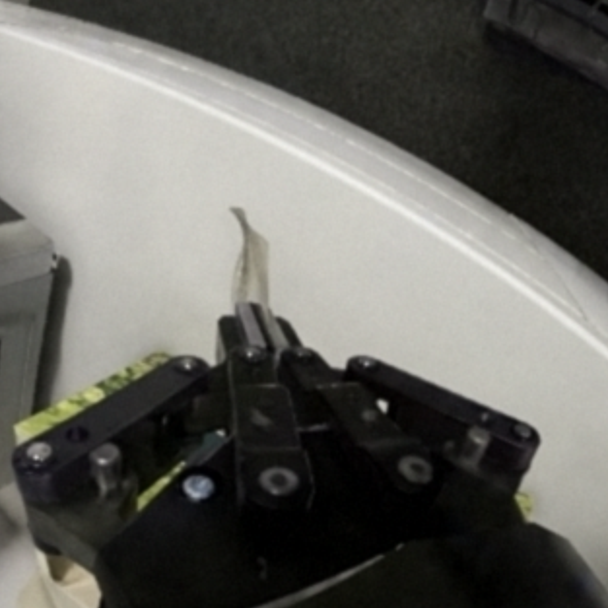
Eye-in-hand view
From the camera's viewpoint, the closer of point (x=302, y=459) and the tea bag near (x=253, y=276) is point (x=302, y=459).
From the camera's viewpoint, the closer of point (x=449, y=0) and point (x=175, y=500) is point (x=175, y=500).
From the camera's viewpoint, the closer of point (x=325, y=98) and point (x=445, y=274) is point (x=445, y=274).
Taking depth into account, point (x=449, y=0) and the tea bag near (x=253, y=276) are 1.069m apart.
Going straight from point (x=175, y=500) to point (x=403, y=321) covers 0.173m.
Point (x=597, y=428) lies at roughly 0.204m from the camera.
